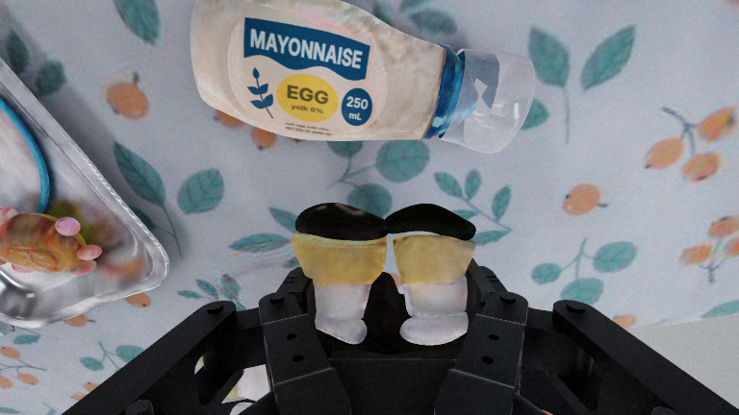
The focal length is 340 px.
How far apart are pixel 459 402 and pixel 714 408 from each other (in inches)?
2.03

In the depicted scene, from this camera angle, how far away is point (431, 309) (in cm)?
13.0

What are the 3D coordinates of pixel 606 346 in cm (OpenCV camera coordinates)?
(5.9, 3.5, 8.5)

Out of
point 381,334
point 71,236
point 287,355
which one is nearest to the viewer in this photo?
point 287,355

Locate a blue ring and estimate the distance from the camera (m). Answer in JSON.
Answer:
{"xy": [34, 149], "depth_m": 0.225}

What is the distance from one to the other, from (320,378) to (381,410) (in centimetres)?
1.4

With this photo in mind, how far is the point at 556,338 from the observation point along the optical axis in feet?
0.330

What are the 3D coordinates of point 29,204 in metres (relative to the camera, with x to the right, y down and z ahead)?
(-0.249, -0.002, 0.251)

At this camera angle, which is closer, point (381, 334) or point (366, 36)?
point (381, 334)

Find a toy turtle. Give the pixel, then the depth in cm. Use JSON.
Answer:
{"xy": [63, 246], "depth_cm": 24.1}

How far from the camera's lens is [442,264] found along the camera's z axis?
0.413ft

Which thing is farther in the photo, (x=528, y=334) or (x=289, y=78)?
(x=289, y=78)

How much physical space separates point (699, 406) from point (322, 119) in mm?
160

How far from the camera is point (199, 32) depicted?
0.153 metres

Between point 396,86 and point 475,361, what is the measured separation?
0.123 meters

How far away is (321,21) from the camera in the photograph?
150mm

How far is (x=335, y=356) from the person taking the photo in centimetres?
8.8

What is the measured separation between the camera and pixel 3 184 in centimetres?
24.4

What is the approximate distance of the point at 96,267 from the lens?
27.6 cm
